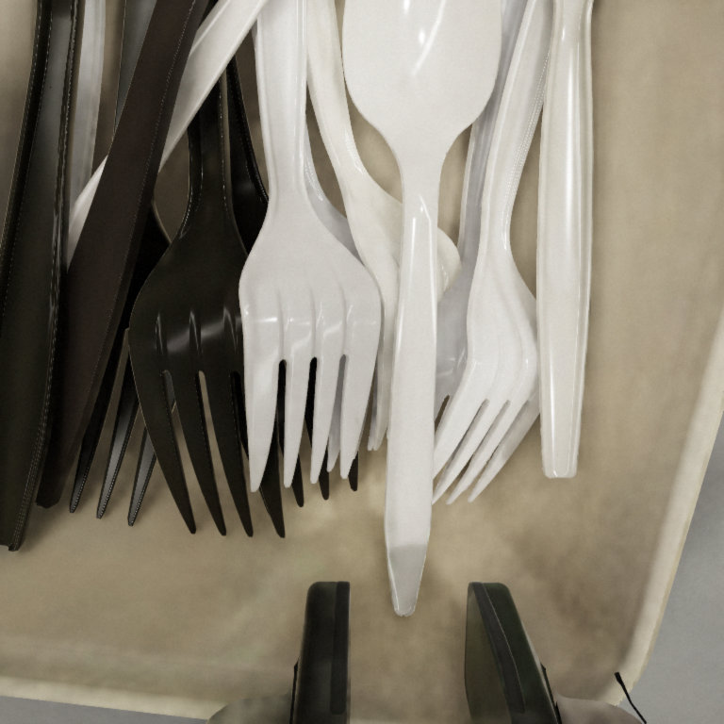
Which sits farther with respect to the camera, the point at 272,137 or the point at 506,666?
the point at 272,137

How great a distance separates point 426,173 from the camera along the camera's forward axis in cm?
13.3

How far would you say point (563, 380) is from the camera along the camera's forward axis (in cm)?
13.8

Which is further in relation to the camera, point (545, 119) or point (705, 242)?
point (545, 119)

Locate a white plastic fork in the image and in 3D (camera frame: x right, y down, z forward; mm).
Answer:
(290, 256), at (-13, -19, 129)

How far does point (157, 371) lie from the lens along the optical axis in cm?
13.4

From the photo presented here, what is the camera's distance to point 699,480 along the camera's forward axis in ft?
0.400

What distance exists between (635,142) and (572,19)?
0.027 meters

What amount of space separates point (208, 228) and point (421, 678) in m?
0.096

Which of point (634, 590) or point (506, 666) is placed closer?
point (506, 666)

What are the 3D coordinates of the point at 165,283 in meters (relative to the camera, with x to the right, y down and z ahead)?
(-0.037, -0.015, 0.133)

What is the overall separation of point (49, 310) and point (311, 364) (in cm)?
5.1

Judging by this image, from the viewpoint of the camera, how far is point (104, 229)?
0.430 ft

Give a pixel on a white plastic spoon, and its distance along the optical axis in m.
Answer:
(408, 59), 0.143 m

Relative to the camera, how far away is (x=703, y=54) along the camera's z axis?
0.117 m

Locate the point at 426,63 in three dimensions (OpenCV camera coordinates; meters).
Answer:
(0.013, -0.060, 0.144)

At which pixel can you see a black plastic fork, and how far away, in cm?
(133, 191), 12.7 cm

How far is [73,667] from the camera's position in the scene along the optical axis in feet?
0.424

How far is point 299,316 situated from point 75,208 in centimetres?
4.9

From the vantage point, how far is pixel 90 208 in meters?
0.131
